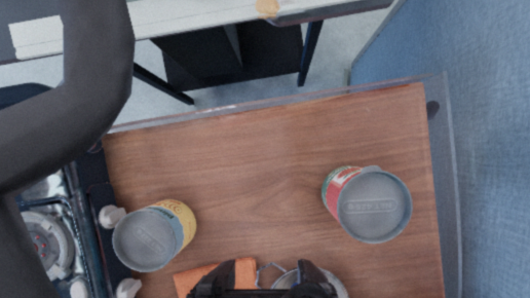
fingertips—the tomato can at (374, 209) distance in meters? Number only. 0.111
